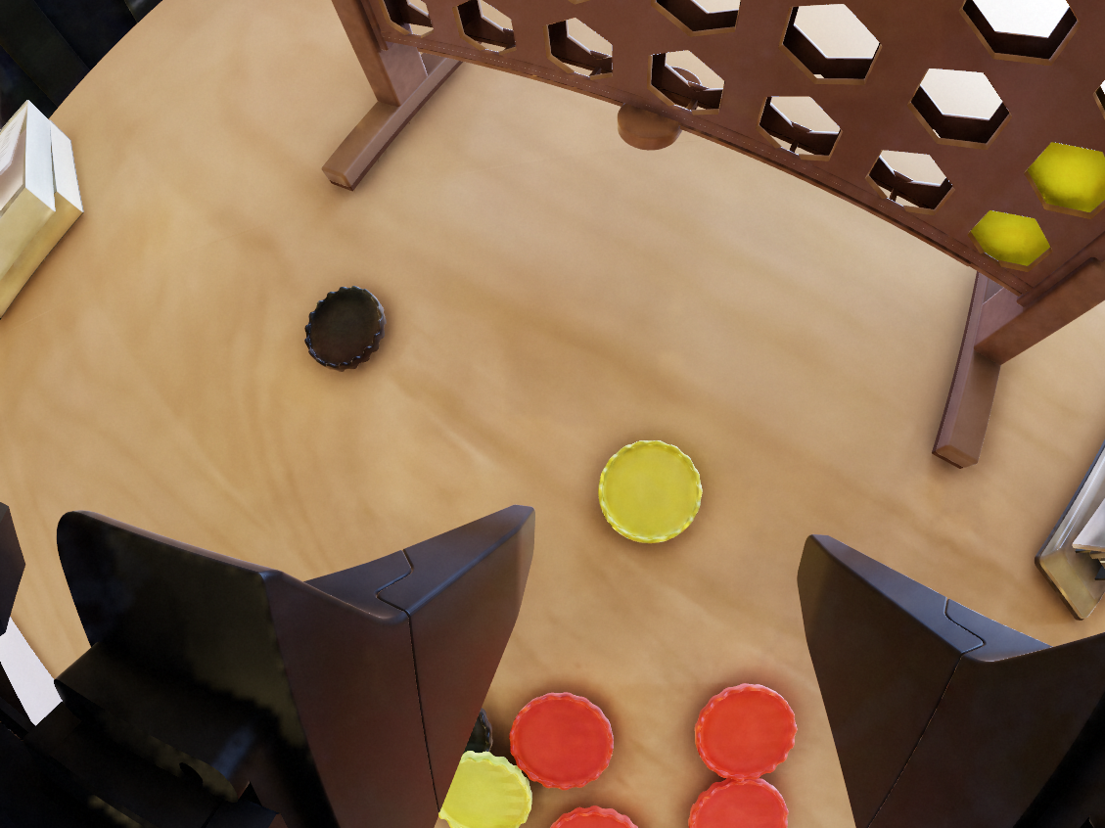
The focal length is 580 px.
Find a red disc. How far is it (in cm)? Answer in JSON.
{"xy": [575, 749], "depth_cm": 15.6}
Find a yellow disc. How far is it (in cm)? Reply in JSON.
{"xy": [631, 483], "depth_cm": 17.8}
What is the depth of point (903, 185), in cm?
15.4
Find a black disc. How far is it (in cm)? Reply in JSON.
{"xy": [357, 320], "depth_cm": 19.2}
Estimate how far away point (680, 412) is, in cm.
18.9
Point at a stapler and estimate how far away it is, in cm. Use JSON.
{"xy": [1092, 550], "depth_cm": 15.5}
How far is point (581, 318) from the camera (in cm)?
19.7
